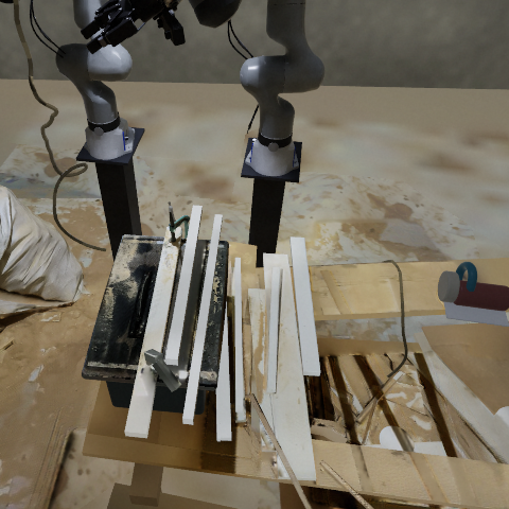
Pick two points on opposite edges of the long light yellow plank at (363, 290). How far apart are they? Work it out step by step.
Actual size ≈ 29.4 cm
Edges: (310, 293), (399, 289)
Size in pixels = sqrt((399 - 310)^2 + (293 - 289)^2) = 89 px
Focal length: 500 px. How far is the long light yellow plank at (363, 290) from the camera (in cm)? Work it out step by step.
Depth = focal length * actual size / size in pixels = 500 * 29.4 / 89 = 165.2 cm
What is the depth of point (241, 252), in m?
1.803
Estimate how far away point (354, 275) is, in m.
1.706
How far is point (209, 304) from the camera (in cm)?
131.1
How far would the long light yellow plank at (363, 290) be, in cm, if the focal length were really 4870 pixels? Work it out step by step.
Depth = focal length * actual size / size in pixels = 4870 * 29.4 / 89 = 1608.7 cm
